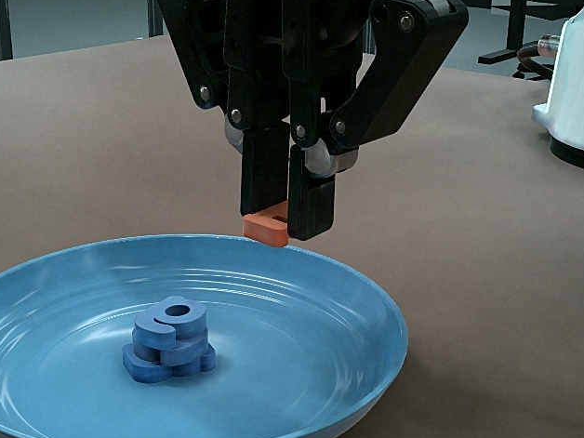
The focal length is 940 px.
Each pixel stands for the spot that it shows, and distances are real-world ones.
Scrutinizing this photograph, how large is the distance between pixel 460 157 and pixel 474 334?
0.299 metres

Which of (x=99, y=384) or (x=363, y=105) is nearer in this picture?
(x=363, y=105)

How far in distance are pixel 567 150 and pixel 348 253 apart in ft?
0.852

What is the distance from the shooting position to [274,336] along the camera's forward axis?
1.442ft

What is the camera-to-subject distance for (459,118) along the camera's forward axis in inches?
33.41

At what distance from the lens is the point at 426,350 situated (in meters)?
0.442

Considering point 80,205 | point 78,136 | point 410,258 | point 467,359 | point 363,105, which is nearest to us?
point 363,105

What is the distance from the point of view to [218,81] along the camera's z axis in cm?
37.3

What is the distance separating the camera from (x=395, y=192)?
25.78 inches

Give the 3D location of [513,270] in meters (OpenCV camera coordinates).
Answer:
(0.124, 0.029, 0.531)

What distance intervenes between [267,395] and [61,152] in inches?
15.81

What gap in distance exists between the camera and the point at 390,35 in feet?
1.018

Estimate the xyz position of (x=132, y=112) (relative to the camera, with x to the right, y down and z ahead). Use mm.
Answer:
(-145, -96, 852)

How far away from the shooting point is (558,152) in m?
0.737

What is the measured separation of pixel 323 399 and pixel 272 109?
0.121 m

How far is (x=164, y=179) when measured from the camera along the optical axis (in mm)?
672

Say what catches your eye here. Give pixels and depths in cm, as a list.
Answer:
- round blue letter (200, 341): 39.7 cm
- blue plate (75, 393): 38.7 cm
